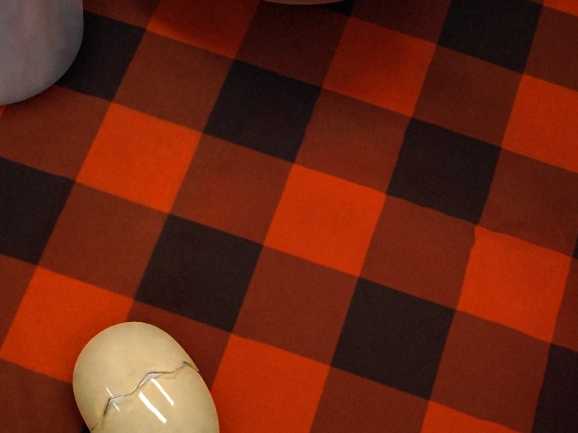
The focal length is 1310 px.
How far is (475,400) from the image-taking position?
51.0cm

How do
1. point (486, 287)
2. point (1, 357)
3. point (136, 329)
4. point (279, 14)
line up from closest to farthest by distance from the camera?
point (136, 329)
point (1, 357)
point (486, 287)
point (279, 14)

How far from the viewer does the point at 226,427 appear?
495 millimetres

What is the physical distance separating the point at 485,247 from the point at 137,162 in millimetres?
148

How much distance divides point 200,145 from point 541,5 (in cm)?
17.6

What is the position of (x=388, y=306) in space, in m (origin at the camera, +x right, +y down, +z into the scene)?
(0.040, 0.036, 0.525)

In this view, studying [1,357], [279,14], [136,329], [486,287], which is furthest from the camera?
[279,14]

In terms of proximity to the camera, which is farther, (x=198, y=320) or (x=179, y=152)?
(x=179, y=152)

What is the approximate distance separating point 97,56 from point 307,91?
0.092 metres

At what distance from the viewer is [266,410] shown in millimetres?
499

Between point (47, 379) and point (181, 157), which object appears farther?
point (181, 157)

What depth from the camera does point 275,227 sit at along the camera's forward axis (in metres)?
0.536

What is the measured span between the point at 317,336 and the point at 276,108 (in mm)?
106

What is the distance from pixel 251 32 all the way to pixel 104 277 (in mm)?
134

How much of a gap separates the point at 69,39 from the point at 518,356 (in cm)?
22.4

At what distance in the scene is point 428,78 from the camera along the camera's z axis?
578mm

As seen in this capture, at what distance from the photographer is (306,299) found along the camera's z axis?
522 mm

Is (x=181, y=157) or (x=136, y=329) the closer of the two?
(x=136, y=329)

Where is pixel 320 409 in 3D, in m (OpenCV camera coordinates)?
(0.012, 0.074, 0.502)

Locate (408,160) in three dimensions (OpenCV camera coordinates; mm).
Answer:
(51, -24, 557)

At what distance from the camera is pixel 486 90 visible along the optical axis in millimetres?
578

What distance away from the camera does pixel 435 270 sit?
1.753 feet

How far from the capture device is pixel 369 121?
56.4 cm
